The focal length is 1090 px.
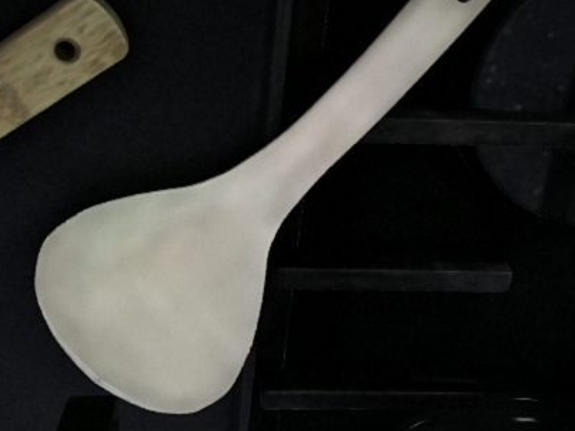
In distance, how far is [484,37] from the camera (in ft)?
1.267

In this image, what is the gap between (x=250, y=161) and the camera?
0.357m

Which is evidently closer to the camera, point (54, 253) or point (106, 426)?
point (106, 426)

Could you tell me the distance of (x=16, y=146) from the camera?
35.4 cm

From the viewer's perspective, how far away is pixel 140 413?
42.0 centimetres

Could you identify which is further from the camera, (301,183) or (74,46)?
(301,183)

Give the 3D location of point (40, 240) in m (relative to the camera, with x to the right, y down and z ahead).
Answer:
(-0.085, 0.009, 0.374)

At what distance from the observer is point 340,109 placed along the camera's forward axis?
351 mm

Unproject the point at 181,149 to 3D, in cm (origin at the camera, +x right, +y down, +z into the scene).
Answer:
(-3.5, -2.2, 36.1)

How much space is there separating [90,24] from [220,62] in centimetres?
4.4

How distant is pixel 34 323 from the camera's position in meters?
0.392

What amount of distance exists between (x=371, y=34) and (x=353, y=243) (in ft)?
0.296

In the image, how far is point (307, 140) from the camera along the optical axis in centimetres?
35.4

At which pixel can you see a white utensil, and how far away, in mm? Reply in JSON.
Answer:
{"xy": [186, 253], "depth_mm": 380}

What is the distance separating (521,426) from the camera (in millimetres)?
498

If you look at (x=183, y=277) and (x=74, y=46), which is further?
(x=183, y=277)

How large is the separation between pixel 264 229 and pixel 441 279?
70 millimetres

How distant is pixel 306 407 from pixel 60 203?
0.416 feet
